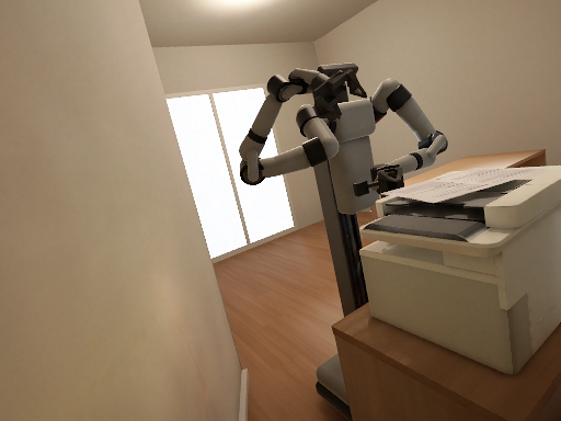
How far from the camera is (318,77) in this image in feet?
2.890

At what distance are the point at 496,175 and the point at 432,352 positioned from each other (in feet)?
1.439

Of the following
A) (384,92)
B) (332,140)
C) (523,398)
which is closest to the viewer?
(523,398)

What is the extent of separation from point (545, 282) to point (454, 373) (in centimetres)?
25.9

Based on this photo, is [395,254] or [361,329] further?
[361,329]

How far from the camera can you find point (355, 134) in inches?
45.52

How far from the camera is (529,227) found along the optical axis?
58.3cm

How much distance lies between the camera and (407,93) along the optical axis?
1.172m

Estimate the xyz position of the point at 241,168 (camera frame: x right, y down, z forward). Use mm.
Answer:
(-129, -140, 1054)

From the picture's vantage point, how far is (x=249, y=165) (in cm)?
102.6

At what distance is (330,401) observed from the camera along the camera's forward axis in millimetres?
1458

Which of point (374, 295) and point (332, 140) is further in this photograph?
point (332, 140)

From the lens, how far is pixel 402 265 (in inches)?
28.75

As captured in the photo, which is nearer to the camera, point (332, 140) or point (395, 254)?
point (395, 254)

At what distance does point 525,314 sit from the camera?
598 mm

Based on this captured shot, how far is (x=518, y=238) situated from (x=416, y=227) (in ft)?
0.552

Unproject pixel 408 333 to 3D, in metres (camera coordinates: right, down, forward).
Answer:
(0.310, 0.300, 0.773)

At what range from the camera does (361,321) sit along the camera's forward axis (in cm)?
86.4

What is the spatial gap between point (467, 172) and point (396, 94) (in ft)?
1.469

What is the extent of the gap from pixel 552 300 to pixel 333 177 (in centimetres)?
74.7

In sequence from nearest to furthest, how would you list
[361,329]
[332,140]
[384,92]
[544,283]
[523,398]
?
1. [523,398]
2. [544,283]
3. [361,329]
4. [332,140]
5. [384,92]

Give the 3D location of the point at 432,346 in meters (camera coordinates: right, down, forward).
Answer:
(0.339, 0.305, 0.712)

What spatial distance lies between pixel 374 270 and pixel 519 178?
0.382 meters
